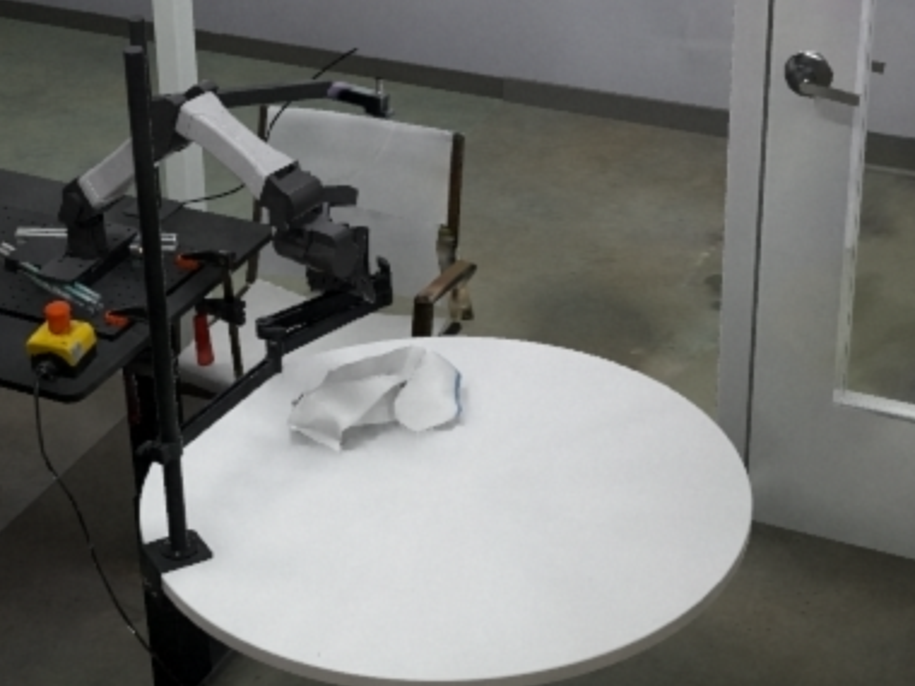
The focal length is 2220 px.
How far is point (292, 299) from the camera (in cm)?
444.9
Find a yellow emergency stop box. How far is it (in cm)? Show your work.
Location: (46, 347)
Edge pixels: (26, 350), (96, 350)
Apparent span = 96 - 26 = 70 px
Physical span ≈ 10.6 cm
Depth = focal length · physical span / apparent span = 2220 · 10.6 / 70 = 336.2 cm
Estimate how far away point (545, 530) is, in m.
3.175
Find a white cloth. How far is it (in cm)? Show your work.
Location: (355, 391)
Edge pixels: (286, 420), (461, 377)
Apparent span = √((461 - 286)² + (420 - 377)²) = 180 px
Physical span ≈ 29.0 cm
Depth = focal length · physical span / apparent span = 2220 · 29.0 / 180 = 357.7 cm
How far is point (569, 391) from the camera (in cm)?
351.5
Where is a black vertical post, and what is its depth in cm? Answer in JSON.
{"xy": [169, 434], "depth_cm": 305.9}
